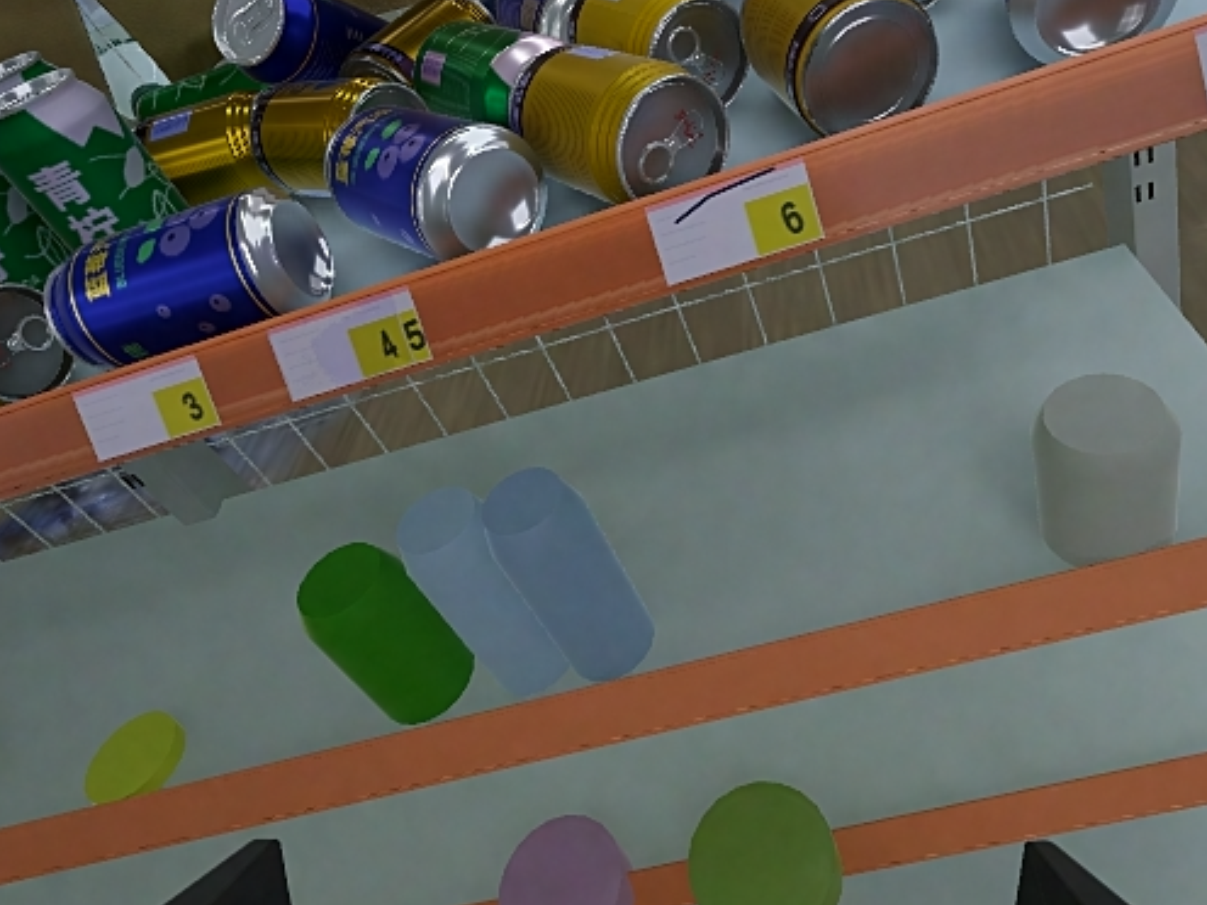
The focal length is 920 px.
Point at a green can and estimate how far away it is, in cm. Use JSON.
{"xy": [103, 193], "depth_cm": 49.2}
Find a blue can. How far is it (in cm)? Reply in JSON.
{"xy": [402, 186], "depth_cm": 39.6}
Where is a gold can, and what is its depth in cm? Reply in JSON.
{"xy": [813, 57], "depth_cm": 37.8}
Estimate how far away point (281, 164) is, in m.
0.517
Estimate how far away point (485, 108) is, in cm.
45.7
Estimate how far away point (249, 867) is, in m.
0.102
